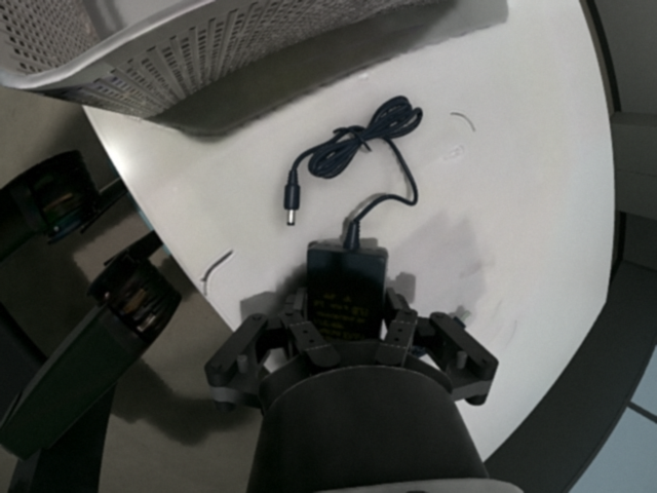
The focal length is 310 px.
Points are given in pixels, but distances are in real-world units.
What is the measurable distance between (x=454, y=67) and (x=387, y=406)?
0.275 metres

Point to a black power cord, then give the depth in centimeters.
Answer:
[351,302], 19.4 centimeters

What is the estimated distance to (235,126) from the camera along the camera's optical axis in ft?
0.575

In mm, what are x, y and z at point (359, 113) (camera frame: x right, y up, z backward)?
(22, 95, -206)

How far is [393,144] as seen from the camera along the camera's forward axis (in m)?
0.213

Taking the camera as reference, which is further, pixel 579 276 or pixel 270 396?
pixel 579 276

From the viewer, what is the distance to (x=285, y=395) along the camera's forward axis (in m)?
0.089

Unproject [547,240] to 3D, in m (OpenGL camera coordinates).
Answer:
(0.314, 0.008, -0.364)

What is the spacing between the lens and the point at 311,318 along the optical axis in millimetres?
206

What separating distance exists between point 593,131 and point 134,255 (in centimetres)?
81.9

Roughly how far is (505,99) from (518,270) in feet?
0.693

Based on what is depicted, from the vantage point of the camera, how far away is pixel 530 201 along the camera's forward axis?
32.1cm

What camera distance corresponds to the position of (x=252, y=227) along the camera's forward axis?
0.644 ft

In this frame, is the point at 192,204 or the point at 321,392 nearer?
the point at 321,392

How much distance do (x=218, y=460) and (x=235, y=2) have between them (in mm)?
1578

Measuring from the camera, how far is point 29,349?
1.232 feet

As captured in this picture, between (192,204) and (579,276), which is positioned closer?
(192,204)

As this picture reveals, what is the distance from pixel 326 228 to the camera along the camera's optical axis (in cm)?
21.8
